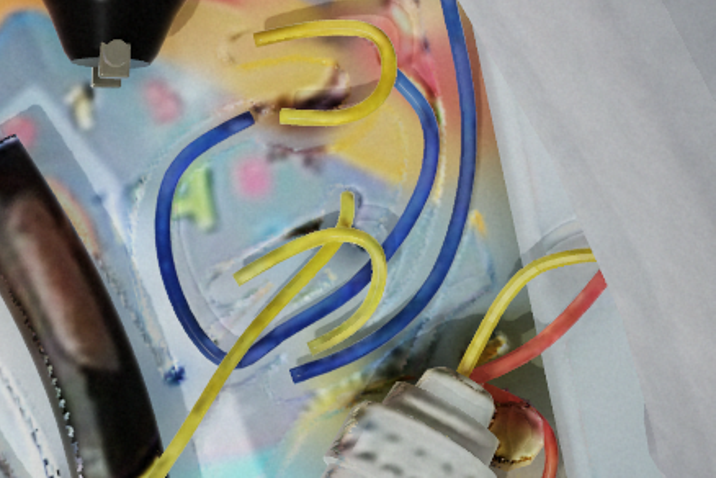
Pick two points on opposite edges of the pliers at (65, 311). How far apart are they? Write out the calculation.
True size ≈ 1.9 cm
Edge pixels: (20, 333), (107, 292)
Apparent size = √((107 − 20)² + (333 − 292)²) = 96 px
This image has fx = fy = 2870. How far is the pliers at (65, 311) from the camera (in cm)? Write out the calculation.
Distance from the camera = focal length × true size / apparent size = 2870 × 1.9 / 96 = 56.8 cm
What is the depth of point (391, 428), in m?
0.56
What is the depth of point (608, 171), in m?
0.30
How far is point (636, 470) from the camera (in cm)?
57.7
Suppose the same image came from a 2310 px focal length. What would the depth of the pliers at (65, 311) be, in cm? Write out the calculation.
Distance from the camera = focal length × true size / apparent size = 2310 × 1.9 / 96 = 45.7 cm
